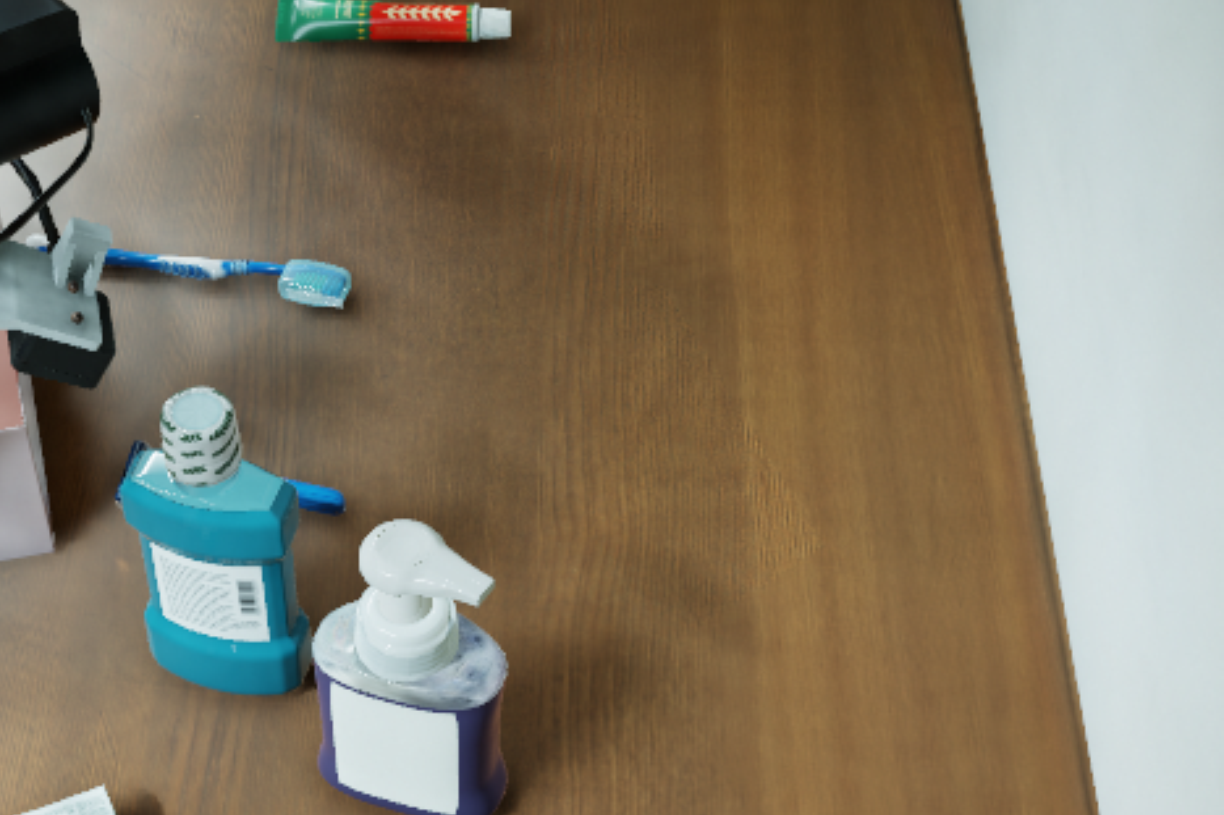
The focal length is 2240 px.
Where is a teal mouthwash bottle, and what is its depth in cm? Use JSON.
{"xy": [252, 630], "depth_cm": 101.7}
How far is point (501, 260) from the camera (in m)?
1.235
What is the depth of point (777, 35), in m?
1.351
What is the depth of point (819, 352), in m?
1.184
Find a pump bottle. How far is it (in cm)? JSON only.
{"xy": [404, 740], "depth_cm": 95.8}
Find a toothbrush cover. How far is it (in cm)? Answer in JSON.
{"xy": [307, 289], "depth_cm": 120.6}
